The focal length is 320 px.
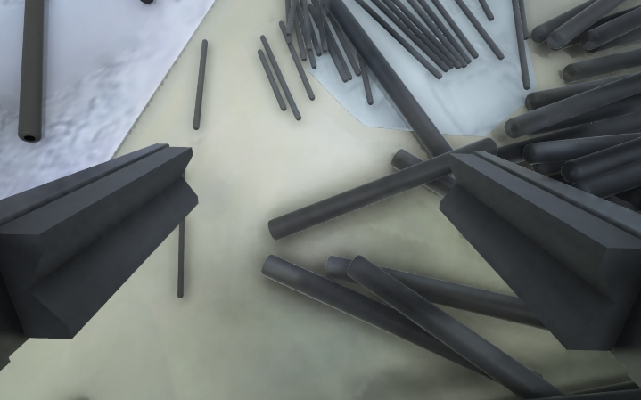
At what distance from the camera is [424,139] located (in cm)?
18.3

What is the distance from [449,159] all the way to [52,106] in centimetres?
23.4

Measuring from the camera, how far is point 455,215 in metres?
0.099

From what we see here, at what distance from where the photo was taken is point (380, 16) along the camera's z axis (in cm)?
22.6

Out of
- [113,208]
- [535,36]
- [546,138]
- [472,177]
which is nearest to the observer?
[113,208]

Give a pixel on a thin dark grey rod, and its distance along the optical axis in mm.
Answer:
[202, 64], 210 mm

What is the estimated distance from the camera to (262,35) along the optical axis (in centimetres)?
22.0

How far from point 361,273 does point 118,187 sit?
10.2cm

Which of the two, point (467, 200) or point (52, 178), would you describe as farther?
point (52, 178)

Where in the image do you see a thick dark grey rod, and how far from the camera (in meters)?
(392,89), 0.193 meters

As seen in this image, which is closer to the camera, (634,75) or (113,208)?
(113,208)

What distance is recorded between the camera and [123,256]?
69mm

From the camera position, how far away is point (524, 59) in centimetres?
21.1

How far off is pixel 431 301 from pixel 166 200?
0.118m

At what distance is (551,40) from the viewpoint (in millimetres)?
203

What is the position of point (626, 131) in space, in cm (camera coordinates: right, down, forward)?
(17.1, -3.8, 18.5)

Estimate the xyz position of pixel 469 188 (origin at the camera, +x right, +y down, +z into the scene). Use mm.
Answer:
(44, -3, 97)

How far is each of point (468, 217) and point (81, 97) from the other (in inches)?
9.13

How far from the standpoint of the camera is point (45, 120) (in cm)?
19.6
